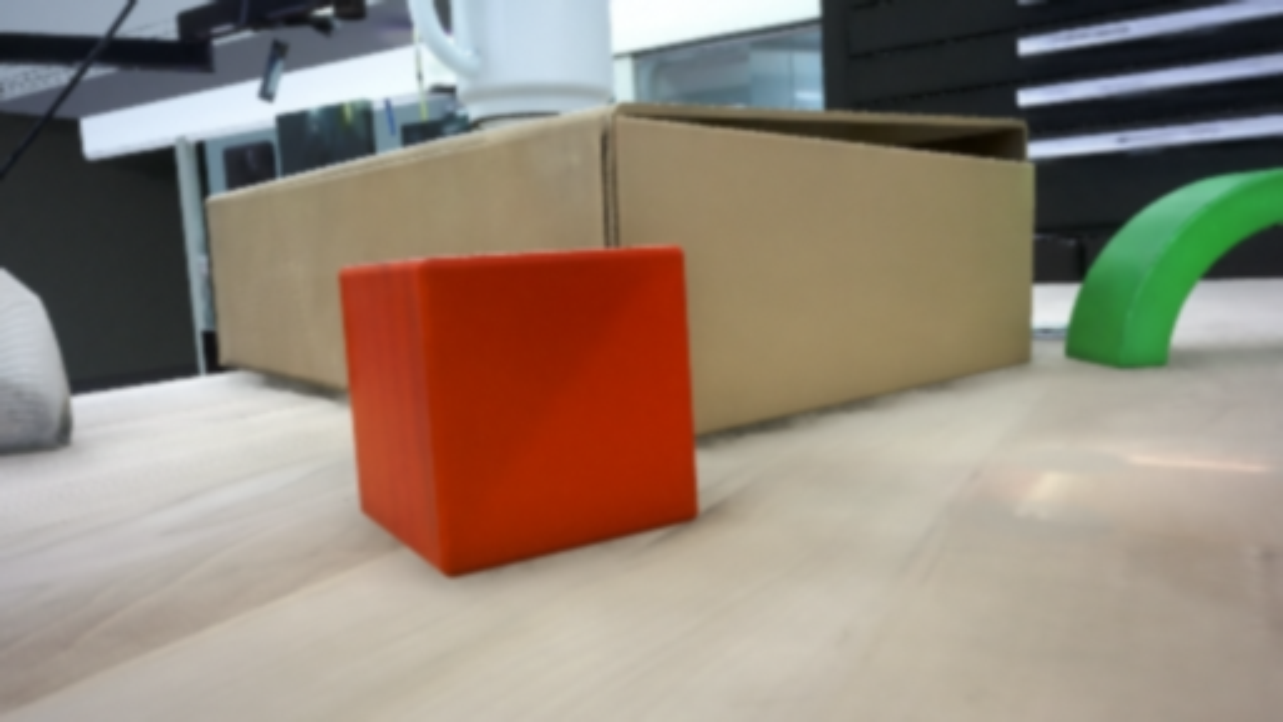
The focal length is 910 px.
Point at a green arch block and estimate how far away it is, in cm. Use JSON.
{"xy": [1131, 284], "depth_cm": 33.2}
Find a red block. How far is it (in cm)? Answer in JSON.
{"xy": [449, 439], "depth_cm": 14.4}
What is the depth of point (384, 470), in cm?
16.9
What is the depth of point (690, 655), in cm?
11.5
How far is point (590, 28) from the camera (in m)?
0.428
